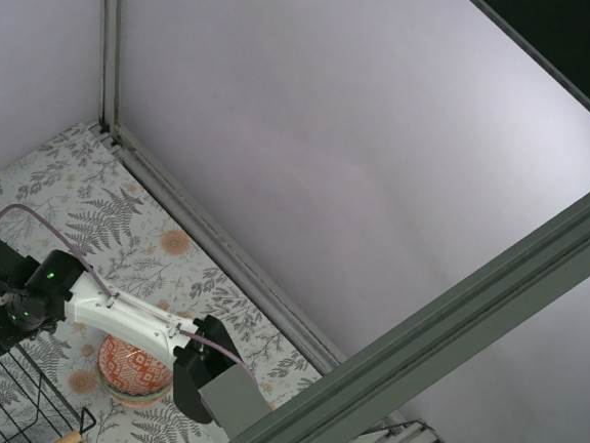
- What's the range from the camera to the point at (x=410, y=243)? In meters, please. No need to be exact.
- 3.9 meters.
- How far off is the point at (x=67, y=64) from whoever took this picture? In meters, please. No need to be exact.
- 4.2 meters.
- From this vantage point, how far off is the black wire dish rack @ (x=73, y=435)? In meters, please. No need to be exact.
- 3.8 meters.
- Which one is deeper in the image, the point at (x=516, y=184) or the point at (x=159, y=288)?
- The point at (x=159, y=288).
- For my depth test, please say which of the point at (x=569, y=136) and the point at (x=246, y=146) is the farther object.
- The point at (x=246, y=146).
